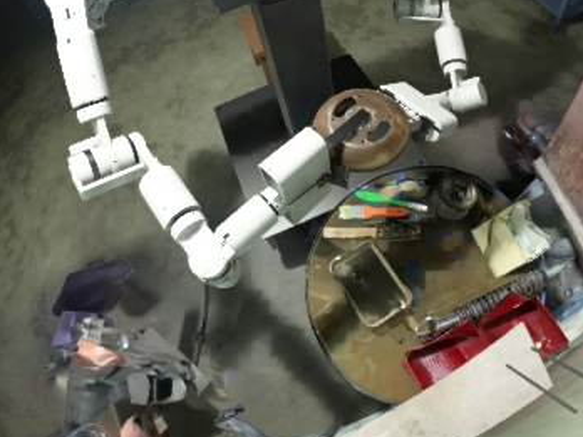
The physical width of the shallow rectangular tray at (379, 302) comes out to 12.2 cm.
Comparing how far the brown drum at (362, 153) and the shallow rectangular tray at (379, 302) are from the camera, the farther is the shallow rectangular tray.
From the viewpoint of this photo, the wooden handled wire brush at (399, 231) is 84.0 cm away.
